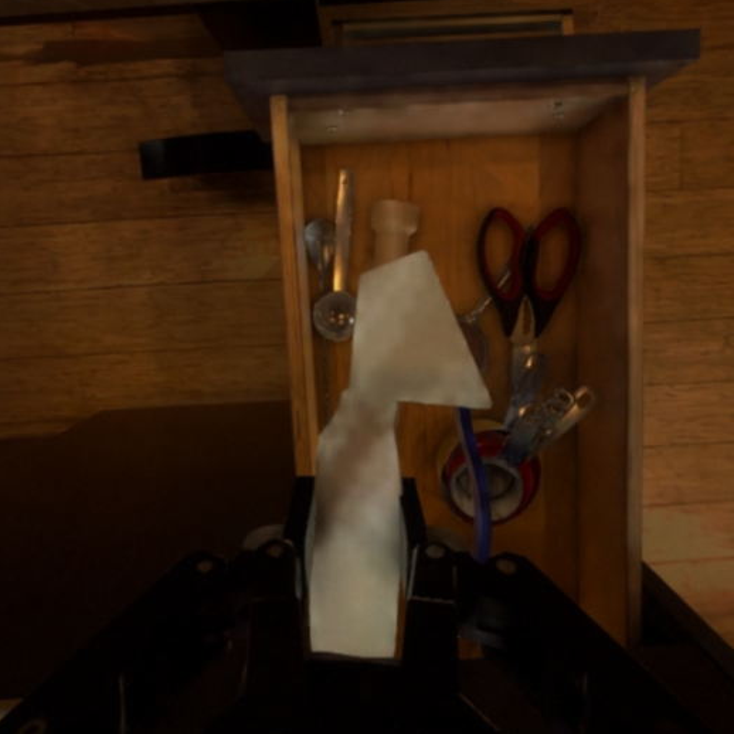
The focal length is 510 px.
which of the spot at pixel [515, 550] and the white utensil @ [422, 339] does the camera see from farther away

The spot at pixel [515, 550].

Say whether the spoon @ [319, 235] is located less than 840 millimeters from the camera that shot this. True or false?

True.

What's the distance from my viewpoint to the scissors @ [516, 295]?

Approximately 445 millimeters.

